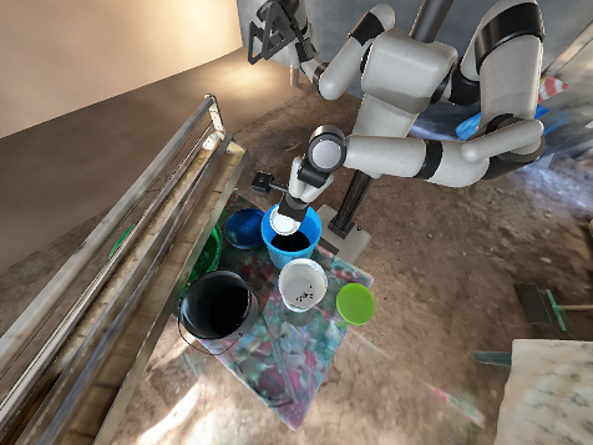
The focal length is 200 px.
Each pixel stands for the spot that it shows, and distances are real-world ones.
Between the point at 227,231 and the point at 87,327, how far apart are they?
440 millimetres

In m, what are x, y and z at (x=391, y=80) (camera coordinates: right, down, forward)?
(0.243, -0.362, 0.509)

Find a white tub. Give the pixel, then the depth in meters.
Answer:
(312,274), 0.661 meters

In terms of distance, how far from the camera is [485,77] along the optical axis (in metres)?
0.354

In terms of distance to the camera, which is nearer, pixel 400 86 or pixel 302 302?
pixel 400 86

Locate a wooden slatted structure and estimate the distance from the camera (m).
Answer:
[111, 364], 0.486 m

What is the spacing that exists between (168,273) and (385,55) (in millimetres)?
829

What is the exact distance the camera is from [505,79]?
1.055ft

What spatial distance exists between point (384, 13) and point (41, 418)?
1.154 m

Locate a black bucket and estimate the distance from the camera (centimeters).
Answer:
(229, 314), 64.8 centimeters

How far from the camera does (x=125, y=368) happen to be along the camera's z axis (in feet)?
1.586

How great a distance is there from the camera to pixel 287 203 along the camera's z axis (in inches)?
18.33

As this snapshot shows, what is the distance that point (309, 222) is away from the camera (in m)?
0.686

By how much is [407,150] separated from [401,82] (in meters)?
0.329

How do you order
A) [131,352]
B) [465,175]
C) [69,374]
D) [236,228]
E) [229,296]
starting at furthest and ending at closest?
[236,228]
[229,296]
[131,352]
[69,374]
[465,175]

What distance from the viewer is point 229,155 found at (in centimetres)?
86.8

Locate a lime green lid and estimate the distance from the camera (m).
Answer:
(363, 311), 0.666 m

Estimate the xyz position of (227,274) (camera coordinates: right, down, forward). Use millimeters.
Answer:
(-198, 152, 565)

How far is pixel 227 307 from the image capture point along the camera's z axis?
0.659 metres

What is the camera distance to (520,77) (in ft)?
1.016

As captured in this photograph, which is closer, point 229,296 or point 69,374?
point 69,374
